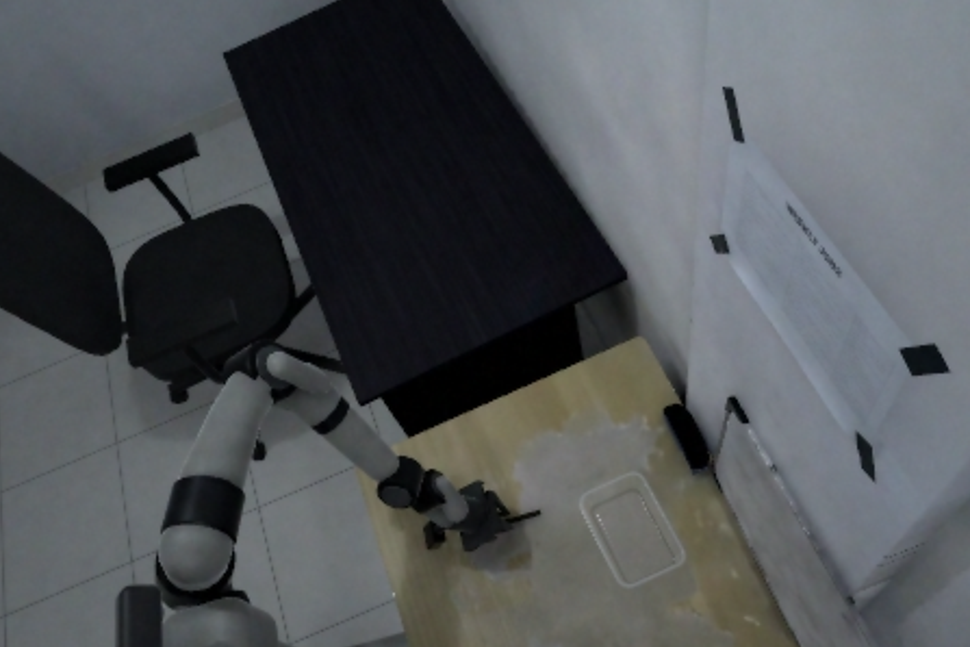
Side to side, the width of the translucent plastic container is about 0.12 metres.
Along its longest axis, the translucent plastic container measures 0.17 metres.
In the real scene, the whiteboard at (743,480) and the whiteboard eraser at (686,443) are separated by 0.17 metres, point to point.
